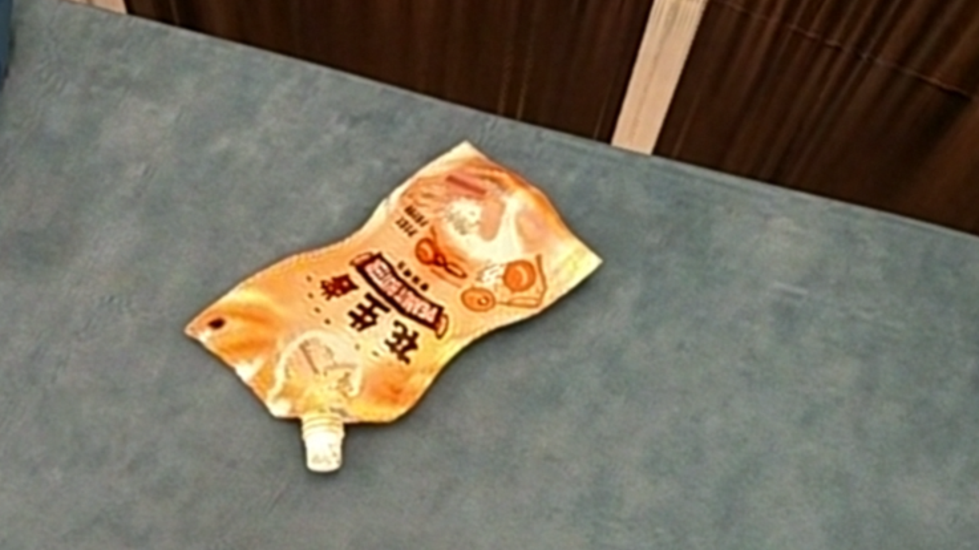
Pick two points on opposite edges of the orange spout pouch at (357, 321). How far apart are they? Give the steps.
Physical size ≈ 17.9 cm
Edges: (258, 395), (536, 189)
Size in pixels = sqrt((536 - 258)^2 + (395 - 189)^2) = 346 px
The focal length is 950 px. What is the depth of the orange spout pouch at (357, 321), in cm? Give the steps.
Depth = focal length * physical size / size in pixels = 950 * 17.9 / 346 = 49.1 cm
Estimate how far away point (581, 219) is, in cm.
54.9
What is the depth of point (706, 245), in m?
0.55
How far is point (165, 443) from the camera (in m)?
0.45
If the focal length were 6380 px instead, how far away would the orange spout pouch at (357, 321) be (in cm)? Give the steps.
Depth = focal length * physical size / size in pixels = 6380 * 17.9 / 346 = 330.1 cm
